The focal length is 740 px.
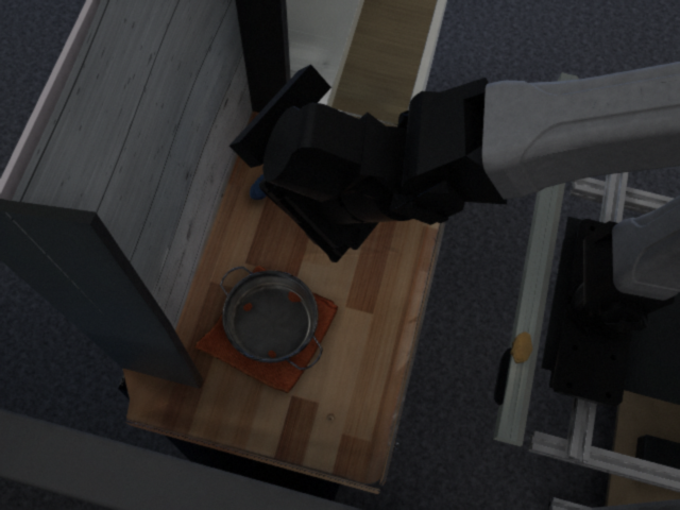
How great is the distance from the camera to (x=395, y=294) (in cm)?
80.9

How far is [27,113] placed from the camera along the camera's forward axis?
1.559m

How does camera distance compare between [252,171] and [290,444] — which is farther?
[252,171]

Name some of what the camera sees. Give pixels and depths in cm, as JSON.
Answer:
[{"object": "silver metal pot", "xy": [241, 329], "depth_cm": 78.2}]

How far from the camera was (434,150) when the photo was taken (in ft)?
1.587

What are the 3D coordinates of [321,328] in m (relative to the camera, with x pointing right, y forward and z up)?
(-0.020, 0.785, -0.079)

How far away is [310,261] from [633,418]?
2.503 feet

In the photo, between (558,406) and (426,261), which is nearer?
(426,261)

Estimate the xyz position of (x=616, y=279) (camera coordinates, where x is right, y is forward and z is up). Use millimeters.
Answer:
(239, 636, -22)

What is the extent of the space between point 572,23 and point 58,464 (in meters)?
1.533

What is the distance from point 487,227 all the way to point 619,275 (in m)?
0.870

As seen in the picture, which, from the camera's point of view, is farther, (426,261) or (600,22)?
(600,22)

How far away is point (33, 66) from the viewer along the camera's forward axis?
160.1 centimetres

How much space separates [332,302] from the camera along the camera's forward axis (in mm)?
800

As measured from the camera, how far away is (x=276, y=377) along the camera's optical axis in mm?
765

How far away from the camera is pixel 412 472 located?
4.338 feet

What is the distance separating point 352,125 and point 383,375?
0.343 meters

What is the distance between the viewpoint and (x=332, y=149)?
0.500 m
